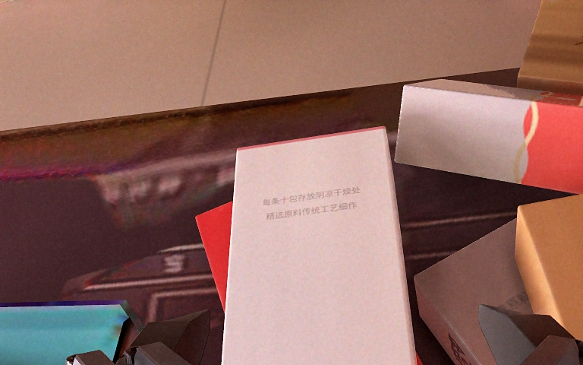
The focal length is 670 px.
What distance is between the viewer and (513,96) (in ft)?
1.28

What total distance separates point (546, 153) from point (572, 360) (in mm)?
250

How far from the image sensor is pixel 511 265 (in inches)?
14.39

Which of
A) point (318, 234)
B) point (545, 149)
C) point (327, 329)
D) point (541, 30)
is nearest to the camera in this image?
point (327, 329)

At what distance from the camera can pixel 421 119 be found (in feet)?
1.32

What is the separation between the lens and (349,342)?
12.16 inches

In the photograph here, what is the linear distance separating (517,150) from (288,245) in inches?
5.59

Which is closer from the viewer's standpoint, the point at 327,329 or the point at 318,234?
the point at 327,329

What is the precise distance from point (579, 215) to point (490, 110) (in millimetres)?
88

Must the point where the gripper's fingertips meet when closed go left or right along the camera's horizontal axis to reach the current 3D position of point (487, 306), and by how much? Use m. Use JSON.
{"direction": "right", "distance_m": 0.045}

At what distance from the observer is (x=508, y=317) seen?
0.19 metres

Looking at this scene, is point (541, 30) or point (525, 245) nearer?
point (525, 245)

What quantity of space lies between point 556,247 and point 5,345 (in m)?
0.32

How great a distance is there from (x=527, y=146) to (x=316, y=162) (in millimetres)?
119

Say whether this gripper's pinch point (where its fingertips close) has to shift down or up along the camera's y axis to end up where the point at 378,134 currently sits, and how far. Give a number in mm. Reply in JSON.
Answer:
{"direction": "up", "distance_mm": 71}

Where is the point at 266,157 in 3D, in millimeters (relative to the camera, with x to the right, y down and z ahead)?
(-14, -14, 394)

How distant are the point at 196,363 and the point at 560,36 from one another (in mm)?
375

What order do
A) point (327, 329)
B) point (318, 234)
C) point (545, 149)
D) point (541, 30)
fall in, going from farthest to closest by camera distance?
point (541, 30)
point (545, 149)
point (318, 234)
point (327, 329)

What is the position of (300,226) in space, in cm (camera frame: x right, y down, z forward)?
(0.5, 2.4, 35.7)

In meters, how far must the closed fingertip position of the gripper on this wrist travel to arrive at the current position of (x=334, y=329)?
0.09

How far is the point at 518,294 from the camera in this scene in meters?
0.35

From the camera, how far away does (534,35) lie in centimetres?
47.2

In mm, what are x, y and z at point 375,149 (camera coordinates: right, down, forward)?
(47, -19, 379)

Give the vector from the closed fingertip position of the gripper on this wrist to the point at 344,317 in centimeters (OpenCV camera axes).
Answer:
(0.7, 2.0, 8.5)

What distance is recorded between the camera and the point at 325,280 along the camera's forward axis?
0.33 meters

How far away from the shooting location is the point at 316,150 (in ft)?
1.27

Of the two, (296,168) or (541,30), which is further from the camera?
(541,30)
